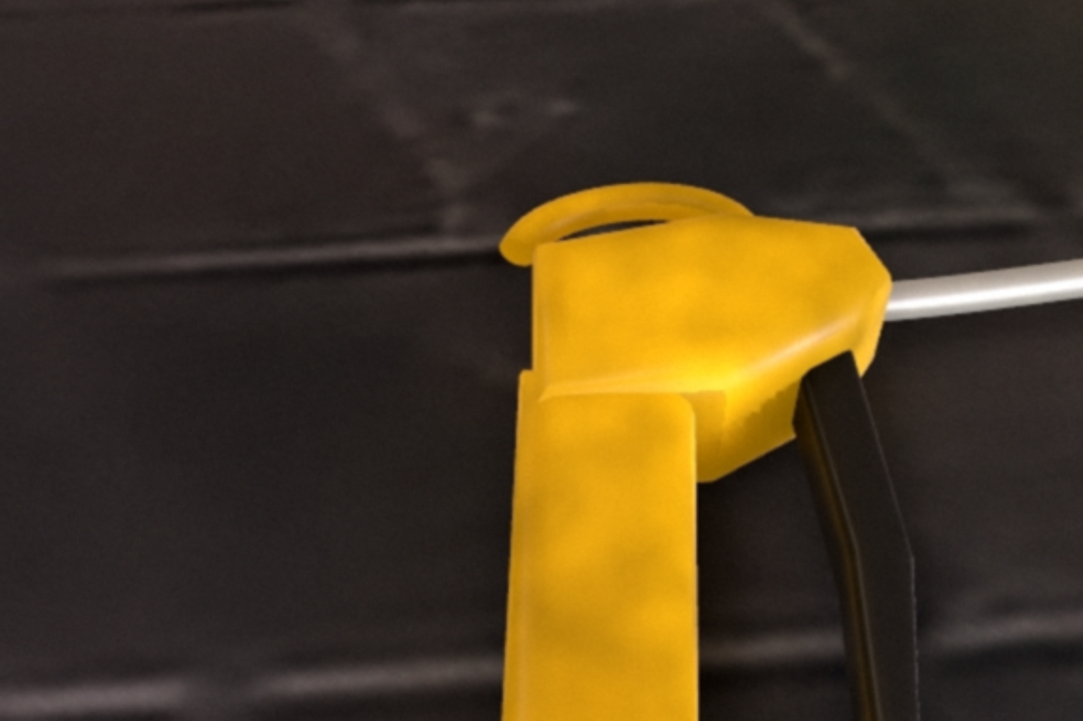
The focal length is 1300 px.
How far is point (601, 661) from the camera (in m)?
0.17
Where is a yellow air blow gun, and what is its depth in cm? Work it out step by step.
Location: (702, 346)
Opposite edges: (850, 227), (850, 692)
Size in pixels = 692 − 227 = 465 px
Actual size ≈ 7.5 cm
Depth = focal length × actual size ÷ size in pixels = 1300 × 7.5 ÷ 465 = 21.0 cm
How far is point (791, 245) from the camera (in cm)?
21.7
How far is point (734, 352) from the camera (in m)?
0.20
